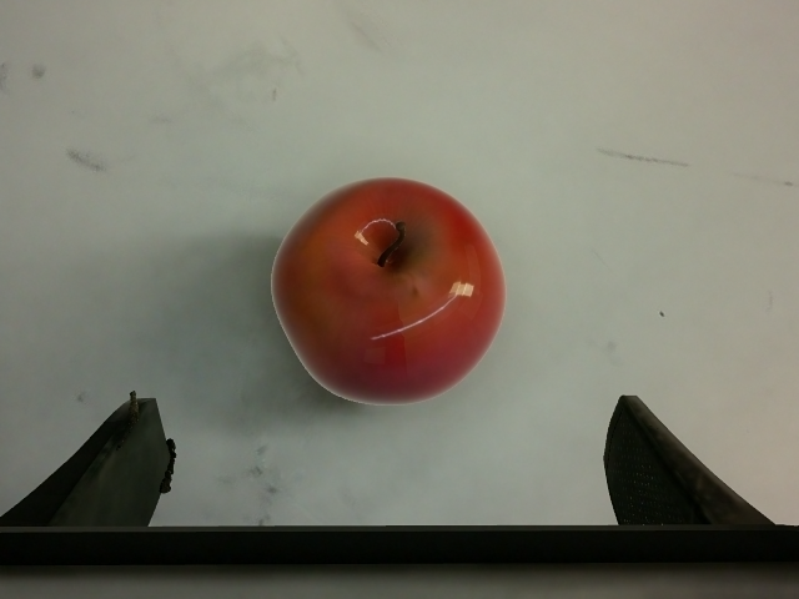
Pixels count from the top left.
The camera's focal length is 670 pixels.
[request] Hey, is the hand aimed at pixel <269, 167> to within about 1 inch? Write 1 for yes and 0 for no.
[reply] 0
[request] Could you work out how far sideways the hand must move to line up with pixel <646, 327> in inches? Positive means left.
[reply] -4.0
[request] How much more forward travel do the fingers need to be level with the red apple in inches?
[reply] 2.7
